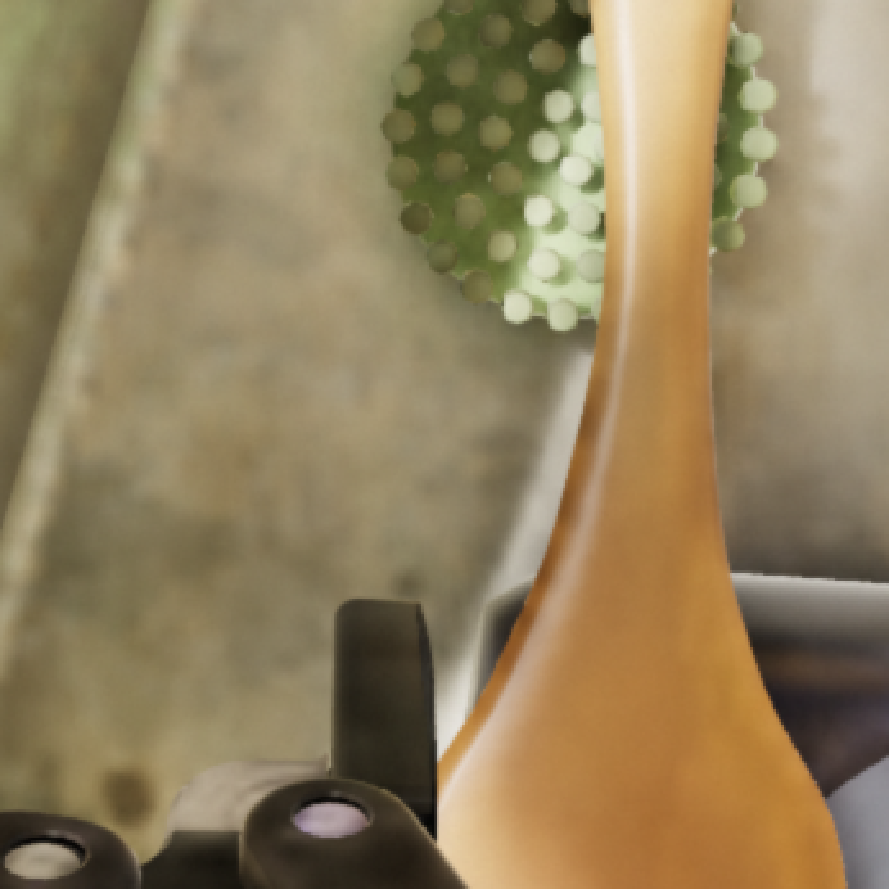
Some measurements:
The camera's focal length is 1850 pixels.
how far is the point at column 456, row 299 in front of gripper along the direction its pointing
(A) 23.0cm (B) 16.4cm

(B)

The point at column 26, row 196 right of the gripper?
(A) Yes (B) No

(B)

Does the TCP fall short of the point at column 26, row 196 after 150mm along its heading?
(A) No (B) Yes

(A)

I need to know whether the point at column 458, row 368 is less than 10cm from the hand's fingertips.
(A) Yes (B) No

(B)

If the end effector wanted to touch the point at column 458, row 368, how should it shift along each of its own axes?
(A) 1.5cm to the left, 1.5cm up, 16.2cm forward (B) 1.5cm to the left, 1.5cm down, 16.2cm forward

(B)

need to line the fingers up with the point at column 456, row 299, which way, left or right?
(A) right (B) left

(B)

